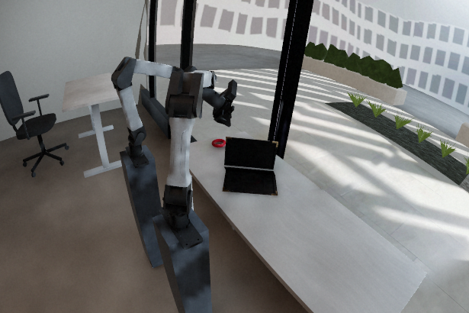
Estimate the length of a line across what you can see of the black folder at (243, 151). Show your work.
Physical size ≈ 22.2 cm
Opposite edges: (225, 150), (276, 155)
Apparent size = √((276 - 225)² + (155 - 150)²) = 51 px
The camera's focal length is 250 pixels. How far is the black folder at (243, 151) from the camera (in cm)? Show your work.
Distance = focal length × physical size / apparent size = 250 × 22.2 / 51 = 108.8 cm
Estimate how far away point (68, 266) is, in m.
1.258
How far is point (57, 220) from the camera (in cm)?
153.8
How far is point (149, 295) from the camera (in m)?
1.262
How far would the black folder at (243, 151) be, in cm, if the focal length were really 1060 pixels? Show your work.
Distance = focal length × physical size / apparent size = 1060 × 22.2 / 51 = 461.4 cm
